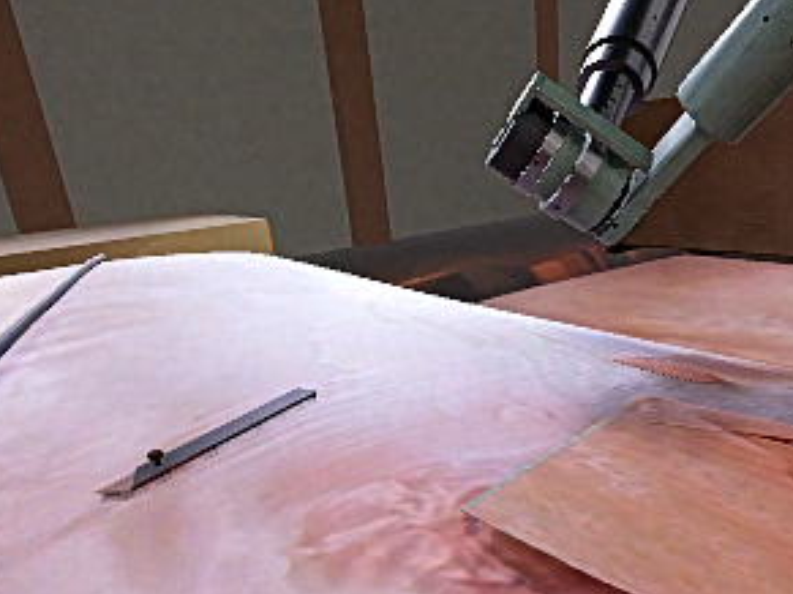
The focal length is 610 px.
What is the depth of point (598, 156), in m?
0.500
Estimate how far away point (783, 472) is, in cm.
32.1
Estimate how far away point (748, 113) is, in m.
0.442
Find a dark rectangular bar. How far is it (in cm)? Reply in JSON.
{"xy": [162, 459], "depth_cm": 39.2}
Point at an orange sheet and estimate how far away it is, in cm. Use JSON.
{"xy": [758, 579], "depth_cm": 23.6}
